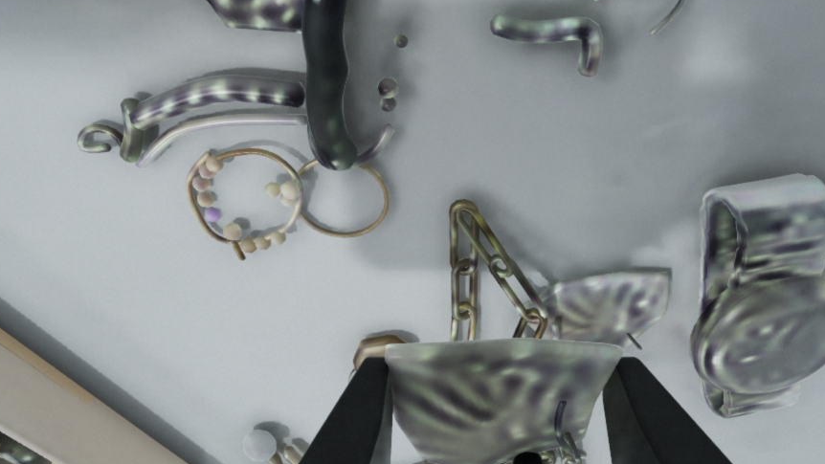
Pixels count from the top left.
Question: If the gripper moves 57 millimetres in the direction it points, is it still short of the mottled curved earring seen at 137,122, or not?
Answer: No

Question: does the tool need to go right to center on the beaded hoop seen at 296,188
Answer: No

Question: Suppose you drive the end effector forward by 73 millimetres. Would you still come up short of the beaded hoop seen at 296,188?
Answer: No

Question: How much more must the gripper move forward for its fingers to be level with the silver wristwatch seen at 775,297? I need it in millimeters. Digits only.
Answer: 32

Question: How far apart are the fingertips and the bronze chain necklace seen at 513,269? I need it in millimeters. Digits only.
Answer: 45

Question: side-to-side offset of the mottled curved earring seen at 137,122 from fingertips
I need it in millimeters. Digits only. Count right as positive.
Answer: -69

